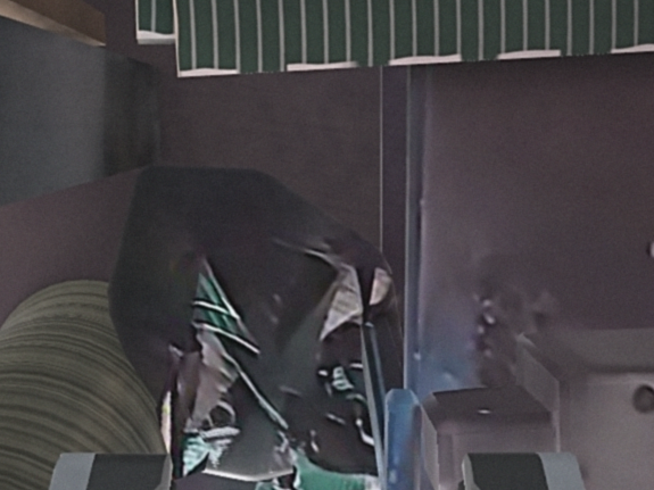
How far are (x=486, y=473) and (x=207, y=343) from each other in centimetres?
78.4

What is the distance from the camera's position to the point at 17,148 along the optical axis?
644 mm

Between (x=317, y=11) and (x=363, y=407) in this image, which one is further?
(x=363, y=407)

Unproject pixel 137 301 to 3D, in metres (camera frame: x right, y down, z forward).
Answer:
(-0.202, 0.060, 0.899)

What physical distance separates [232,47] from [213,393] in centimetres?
58.4

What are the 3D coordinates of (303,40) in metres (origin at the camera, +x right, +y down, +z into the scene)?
(-0.011, -0.096, 0.390)

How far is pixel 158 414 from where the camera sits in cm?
91.0

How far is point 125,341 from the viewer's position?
3.124 ft

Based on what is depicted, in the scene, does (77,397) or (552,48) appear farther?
(77,397)

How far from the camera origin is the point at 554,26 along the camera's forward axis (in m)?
0.390

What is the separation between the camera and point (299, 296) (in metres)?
0.886

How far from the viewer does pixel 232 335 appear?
0.863 m

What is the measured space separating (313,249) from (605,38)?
52.8 cm

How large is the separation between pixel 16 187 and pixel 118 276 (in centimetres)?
28.7

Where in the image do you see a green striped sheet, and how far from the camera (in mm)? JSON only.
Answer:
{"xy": [151, 24], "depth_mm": 390}

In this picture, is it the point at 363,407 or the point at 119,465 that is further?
the point at 363,407

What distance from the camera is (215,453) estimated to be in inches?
38.97

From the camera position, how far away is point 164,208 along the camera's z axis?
0.866 meters
